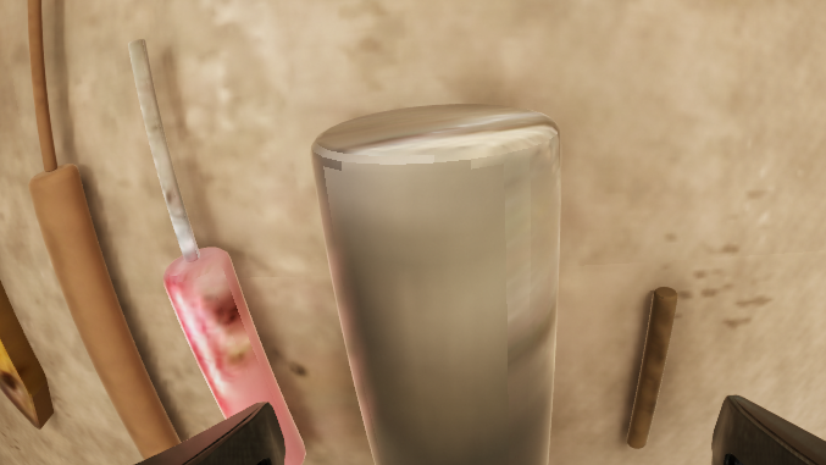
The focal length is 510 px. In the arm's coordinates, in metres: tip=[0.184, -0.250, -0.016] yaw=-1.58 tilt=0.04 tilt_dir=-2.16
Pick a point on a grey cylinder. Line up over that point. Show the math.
Grey cylinder: pixel (461, 278)
Going straight down, the gripper lands at: (493, 407)
Error right in the image ~ -0.005 m
Error up in the image ~ 0.032 m
Image right, in the arm's axes = (cos(yaw), sin(yaw)) = (cos(-1.58), sin(-1.58)) = (-0.009, -1.000)
Image up, in the arm's axes = (-sin(yaw), cos(yaw)) = (1.000, -0.009)
Move = error right * image right + error up * image up = -0.005 * (-0.009, -1.000) + 0.032 * (1.000, -0.009) = (0.032, 0.005) m
Goal = tip + move = (0.184, -0.250) + (0.032, 0.005) = (0.216, -0.245) m
Length of the move = sqrt(0.032**2 + 0.005**2) = 0.032 m
Lined up to begin with (within 0.02 m)? 0.032 >= 0.02, so no
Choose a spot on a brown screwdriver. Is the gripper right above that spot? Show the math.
Brown screwdriver: pixel (76, 222)
Going straight down, the gripper lands at: (493, 407)
Error right in the image ~ -0.126 m
Error up in the image ~ 0.033 m
Image right, in the arm's axes = (cos(yaw), sin(yaw)) = (cos(-1.58), sin(-1.58)) = (-0.009, -1.000)
Image up, in the arm's axes = (-sin(yaw), cos(yaw)) = (1.000, -0.009)
Move = error right * image right + error up * image up = -0.126 * (-0.009, -1.000) + 0.033 * (1.000, -0.009) = (0.034, 0.126) m
Goal = tip + move = (0.184, -0.250) + (0.034, 0.126) = (0.218, -0.124) m
Length of the move = sqrt(0.034**2 + 0.126**2) = 0.131 m
Lined up (within 0.02 m)? 0.131 >= 0.02, so no
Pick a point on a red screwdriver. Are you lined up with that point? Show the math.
Red screwdriver: pixel (216, 350)
Going straight down, the gripper lands at: (493, 407)
Error right in the image ~ -0.079 m
Error up in the image ~ -0.006 m (measured in the arm's xy plane; from this camera angle, the point appears above the landing spot)
Image right, in the arm's axes = (cos(yaw), sin(yaw)) = (cos(-1.58), sin(-1.58)) = (-0.009, -1.000)
Image up, in the arm's axes = (-sin(yaw), cos(yaw)) = (1.000, -0.009)
Move = error right * image right + error up * image up = -0.079 * (-0.009, -1.000) + (-0.006) * (1.000, -0.009) = (-0.005, 0.079) m
Goal = tip + move = (0.184, -0.250) + (-0.005, 0.079) = (0.179, -0.171) m
Length of the move = sqrt((-0.005)**2 + 0.079**2) = 0.079 m
Lined up (within 0.02 m)? 0.079 >= 0.02, so no
